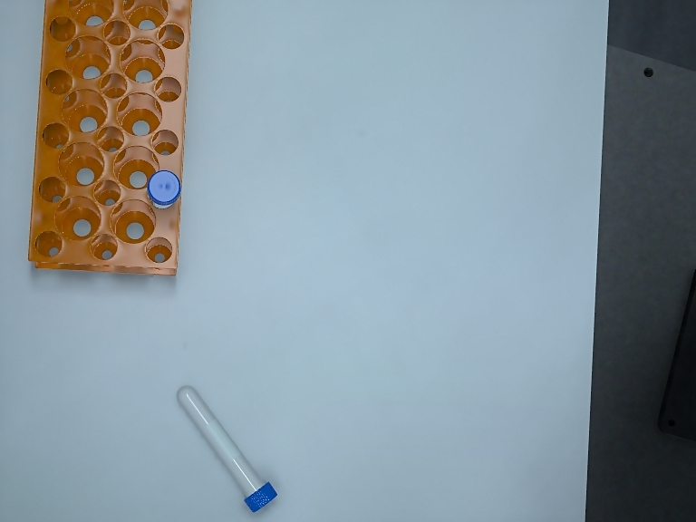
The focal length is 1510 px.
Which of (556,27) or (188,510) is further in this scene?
(556,27)

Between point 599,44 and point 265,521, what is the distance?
427 millimetres

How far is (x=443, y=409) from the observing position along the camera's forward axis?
3.548 ft

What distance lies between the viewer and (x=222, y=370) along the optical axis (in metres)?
1.066

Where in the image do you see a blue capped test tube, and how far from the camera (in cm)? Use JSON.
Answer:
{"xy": [202, 415], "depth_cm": 104.5}

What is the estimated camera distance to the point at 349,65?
1100 mm

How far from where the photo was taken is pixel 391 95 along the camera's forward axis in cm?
110.2

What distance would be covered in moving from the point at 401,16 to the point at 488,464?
0.332m

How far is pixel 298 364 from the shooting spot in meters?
1.073

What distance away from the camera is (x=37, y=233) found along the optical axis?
1009 mm

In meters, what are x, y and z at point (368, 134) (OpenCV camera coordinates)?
(0.015, -0.092, 1.096)

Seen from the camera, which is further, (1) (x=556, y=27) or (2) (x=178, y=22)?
(1) (x=556, y=27)

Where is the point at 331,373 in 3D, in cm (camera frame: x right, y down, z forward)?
(-1.2, 8.0, 107.5)

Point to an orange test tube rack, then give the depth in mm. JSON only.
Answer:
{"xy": [99, 41], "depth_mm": 1073}

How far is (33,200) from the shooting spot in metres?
1.011

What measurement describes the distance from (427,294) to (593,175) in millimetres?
153

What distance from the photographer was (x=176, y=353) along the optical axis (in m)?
1.064

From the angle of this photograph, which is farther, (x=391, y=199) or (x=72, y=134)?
(x=391, y=199)

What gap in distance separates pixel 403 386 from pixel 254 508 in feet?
0.452
